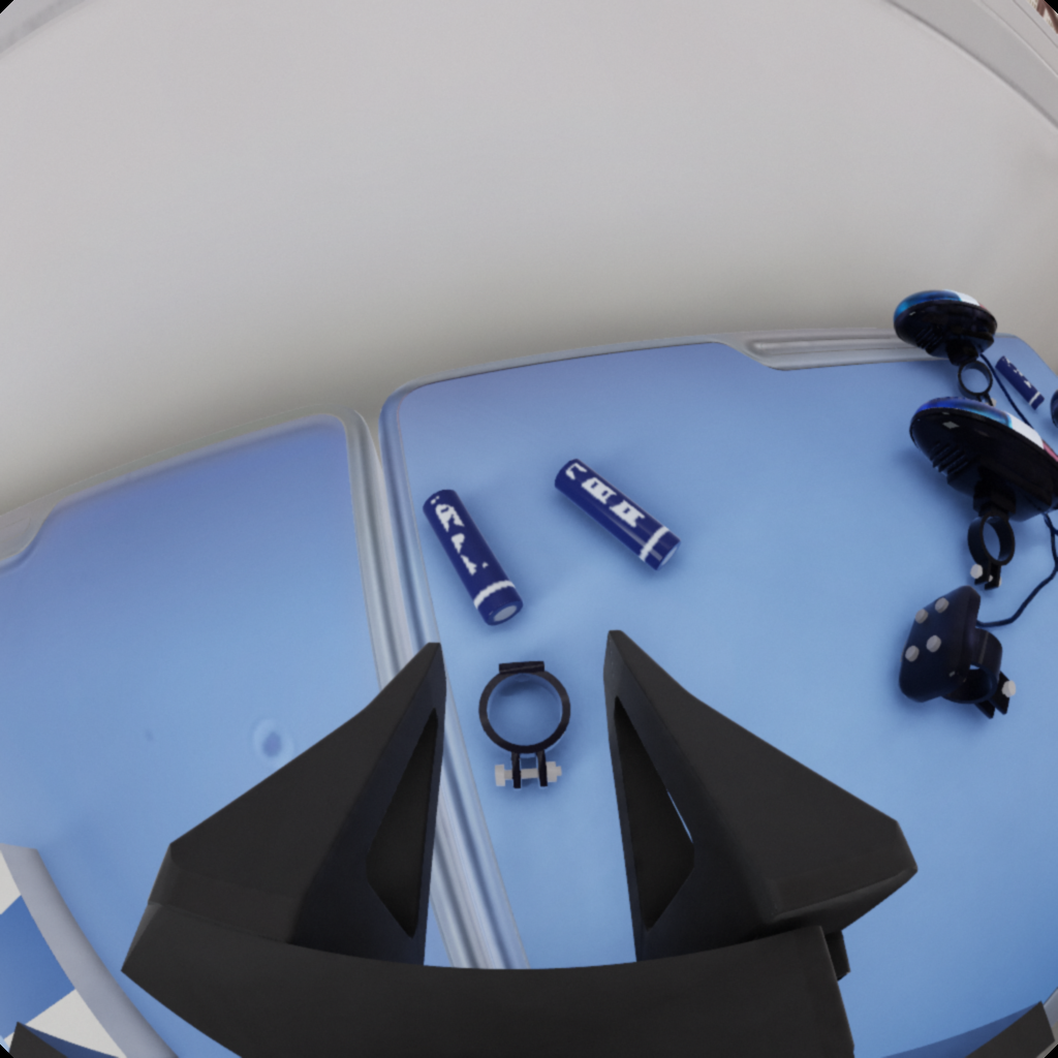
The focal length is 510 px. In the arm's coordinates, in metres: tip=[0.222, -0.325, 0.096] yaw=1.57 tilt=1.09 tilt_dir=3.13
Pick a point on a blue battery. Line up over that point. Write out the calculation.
Blue battery: pixel (584, 494)
Going straight down, the gripper lands at: (523, 702)
Offset right in the image ≈ 0.022 m
Offset up in the image ≈ 0.070 m
Image right, in the arm's axes = (cos(yaw), sin(yaw)) = (cos(1.57), sin(1.57)) = (0.001, 1.000)
Image up, in the arm's axes = (-sin(yaw), cos(yaw)) = (-1.000, 0.001)
Move = offset right × image right + offset up × image up = 0.022 × (0.001, 1.000) + 0.070 × (-1.000, 0.001) = (-0.070, 0.022) m
Goal = tip + move = (0.222, -0.325) + (-0.070, 0.022) = (0.152, -0.303) m
Distance to move = √((-0.070)² + 0.022²) = 0.073 m
Lined up to begin with (within 0.02 m)? 0.073 ≥ 0.02, so no
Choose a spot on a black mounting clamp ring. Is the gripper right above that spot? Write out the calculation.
Black mounting clamp ring: pixel (990, 572)
Going straight down, the gripper lands at: (523, 702)
Offset right in the image ≈ 0.214 m
Offset up in the image ≈ 0.032 m
Image right, in the arm's axes = (cos(yaw), sin(yaw)) = (cos(1.57), sin(1.57)) = (0.001, 1.000)
Image up, in the arm's axes = (-sin(yaw), cos(yaw)) = (-1.000, 0.001)
Move = offset right × image right + offset up × image up = 0.214 × (0.001, 1.000) + 0.032 × (-1.000, 0.001) = (-0.032, 0.214) m
Goal = tip + move = (0.222, -0.325) + (-0.032, 0.214) = (0.190, -0.111) m
Distance to move = √((-0.032)² + 0.214²) = 0.216 m
Lined up (within 0.02 m)? 0.216 ≥ 0.02, so no
